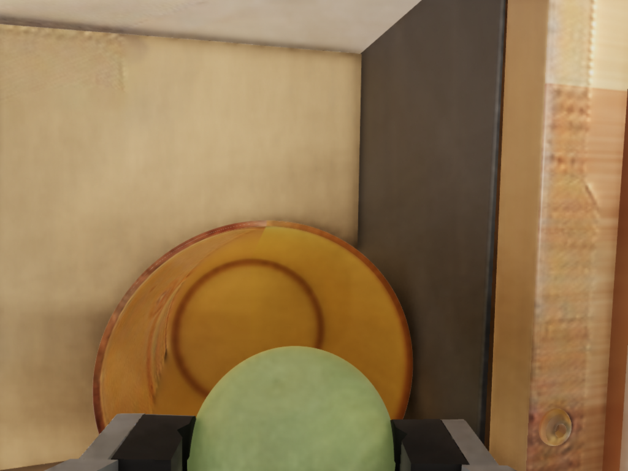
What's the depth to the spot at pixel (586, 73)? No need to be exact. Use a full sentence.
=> The camera's distance to the spot at pixel (586, 73) comes out to 0.08 m.
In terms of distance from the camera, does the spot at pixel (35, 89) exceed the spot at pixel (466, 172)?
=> Yes.
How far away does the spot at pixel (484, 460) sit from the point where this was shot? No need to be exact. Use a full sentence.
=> Along the camera's viewing axis, the spot at pixel (484, 460) is 0.07 m out.
